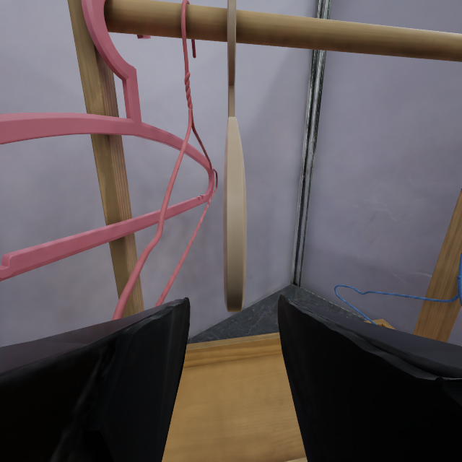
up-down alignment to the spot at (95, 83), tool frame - 3.0 inches up.
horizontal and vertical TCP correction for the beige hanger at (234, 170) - 0.0 inches to the right and 1.8 inches up.
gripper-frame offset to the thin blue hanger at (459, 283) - 12.5 inches to the right, 6.1 inches down and 6.4 inches forward.
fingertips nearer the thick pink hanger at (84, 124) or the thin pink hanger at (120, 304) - The thin pink hanger.
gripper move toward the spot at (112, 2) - 4.1 inches to the left, 5.3 inches up and 8.1 inches forward.
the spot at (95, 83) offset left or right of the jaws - 4.8 inches to the left.
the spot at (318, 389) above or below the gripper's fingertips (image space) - Below.
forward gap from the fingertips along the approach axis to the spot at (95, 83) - 7.0 inches.
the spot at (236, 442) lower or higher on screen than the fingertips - Lower.
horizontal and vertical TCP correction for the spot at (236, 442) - 0.3 inches to the right and 15.9 inches down.
